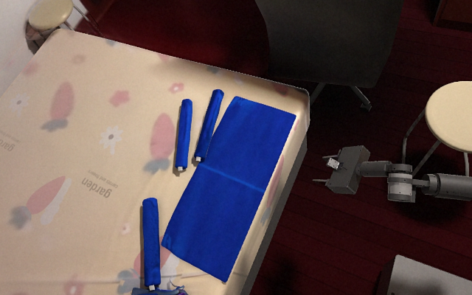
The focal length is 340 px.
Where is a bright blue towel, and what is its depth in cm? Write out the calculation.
Pixel: (252, 137)
Edges: (192, 264), (260, 103)
Apparent size = sqrt((260 - 192)**2 + (264 - 103)**2) = 175 px
Physical size ~ 69.0 cm
Depth = focal length * physical size / apparent size = 340 * 69.0 / 175 = 134.1 cm
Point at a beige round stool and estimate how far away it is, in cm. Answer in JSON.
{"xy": [48, 20], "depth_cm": 211.1}
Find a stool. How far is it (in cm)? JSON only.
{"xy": [448, 109], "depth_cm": 134.3}
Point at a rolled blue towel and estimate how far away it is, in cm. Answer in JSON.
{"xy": [210, 122], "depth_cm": 140.6}
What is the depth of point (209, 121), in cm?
140.8
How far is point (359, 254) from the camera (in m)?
1.625
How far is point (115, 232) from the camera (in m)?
1.321
